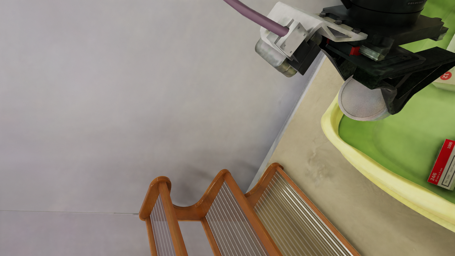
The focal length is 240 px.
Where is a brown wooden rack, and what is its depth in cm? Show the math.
Position in the image: (229, 227)
Edge pixels: (140, 209), (318, 209)
Apparent size = 318 - 140 = 178 px
True size ≈ 36.7 cm
Depth = focal length · true size / apparent size = 240 · 36.7 / 178 = 49.5 cm
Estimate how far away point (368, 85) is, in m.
0.189
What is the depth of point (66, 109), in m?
0.445
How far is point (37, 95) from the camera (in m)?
0.415
